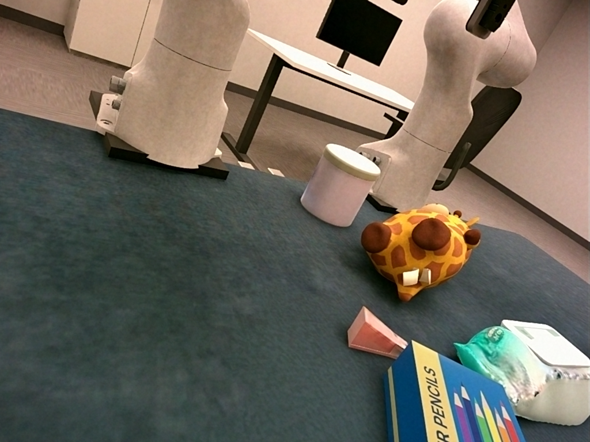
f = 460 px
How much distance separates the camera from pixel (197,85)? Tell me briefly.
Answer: Seen from the camera, pixel (197,85) lies at a depth of 599 millimeters.
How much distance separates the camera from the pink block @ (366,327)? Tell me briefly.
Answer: Seen from the camera, the pink block @ (366,327) lies at a depth of 458 millimeters.
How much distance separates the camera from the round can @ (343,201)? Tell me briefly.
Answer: Seen from the camera, the round can @ (343,201) lies at a depth of 708 millimeters.
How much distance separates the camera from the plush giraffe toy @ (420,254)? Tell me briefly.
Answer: Seen from the camera, the plush giraffe toy @ (420,254) lies at a depth of 565 millimeters.
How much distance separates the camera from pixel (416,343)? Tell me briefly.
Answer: Seen from the camera, pixel (416,343) lies at a depth of 429 millimeters.
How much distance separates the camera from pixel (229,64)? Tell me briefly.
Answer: Seen from the camera, pixel (229,64) lies at a depth of 616 millimeters.
